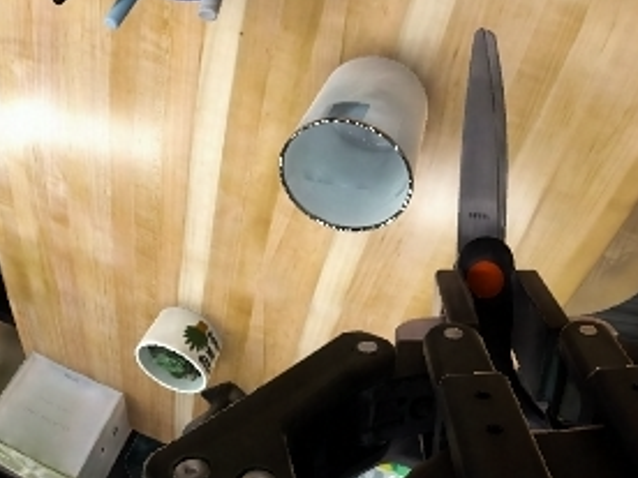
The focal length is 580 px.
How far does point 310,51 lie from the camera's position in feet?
1.229

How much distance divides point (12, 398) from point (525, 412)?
77.5 centimetres

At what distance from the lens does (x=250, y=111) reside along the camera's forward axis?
0.419m

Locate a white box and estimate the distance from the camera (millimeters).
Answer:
(84, 430), 719 millimeters

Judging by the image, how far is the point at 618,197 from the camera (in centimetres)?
38.2

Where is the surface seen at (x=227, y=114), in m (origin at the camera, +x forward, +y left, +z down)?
(0.426, 0.069, -0.092)

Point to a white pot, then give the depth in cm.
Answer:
(174, 345), 55.5 cm

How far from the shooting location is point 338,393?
4.08 inches

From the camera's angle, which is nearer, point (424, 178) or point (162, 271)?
point (424, 178)

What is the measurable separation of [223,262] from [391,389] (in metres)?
0.433

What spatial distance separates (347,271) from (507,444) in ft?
1.379

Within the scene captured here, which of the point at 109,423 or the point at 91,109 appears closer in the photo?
the point at 91,109

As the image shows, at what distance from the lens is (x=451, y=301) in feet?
0.458

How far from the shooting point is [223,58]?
396 millimetres

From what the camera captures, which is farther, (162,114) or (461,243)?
(162,114)

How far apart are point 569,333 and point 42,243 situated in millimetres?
606

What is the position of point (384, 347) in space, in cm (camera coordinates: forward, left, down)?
(11.6, -1.3, 2.2)

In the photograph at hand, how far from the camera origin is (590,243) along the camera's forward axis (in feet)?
1.360

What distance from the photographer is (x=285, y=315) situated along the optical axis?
55.9 cm
